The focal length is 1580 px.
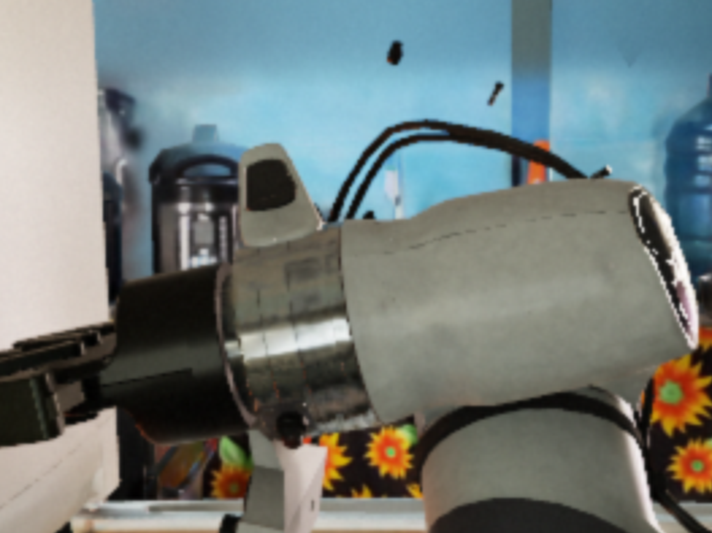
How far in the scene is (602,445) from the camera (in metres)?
0.68

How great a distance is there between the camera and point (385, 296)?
0.64 metres

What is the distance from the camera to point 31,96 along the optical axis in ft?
3.53

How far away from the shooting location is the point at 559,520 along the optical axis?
2.104 feet

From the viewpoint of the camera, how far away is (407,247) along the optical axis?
644 millimetres

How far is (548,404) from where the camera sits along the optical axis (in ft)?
2.23

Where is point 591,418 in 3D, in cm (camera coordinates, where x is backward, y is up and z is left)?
(-68.2, -6.4, -9.8)

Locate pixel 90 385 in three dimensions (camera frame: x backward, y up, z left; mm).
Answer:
(-659, -50, 112)

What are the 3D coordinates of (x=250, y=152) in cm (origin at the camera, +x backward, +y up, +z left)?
(-70.6, 5.1, 4.7)

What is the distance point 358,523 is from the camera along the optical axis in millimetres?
1248

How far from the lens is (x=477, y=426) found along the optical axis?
2.237ft

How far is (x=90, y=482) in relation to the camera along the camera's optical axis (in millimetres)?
1220
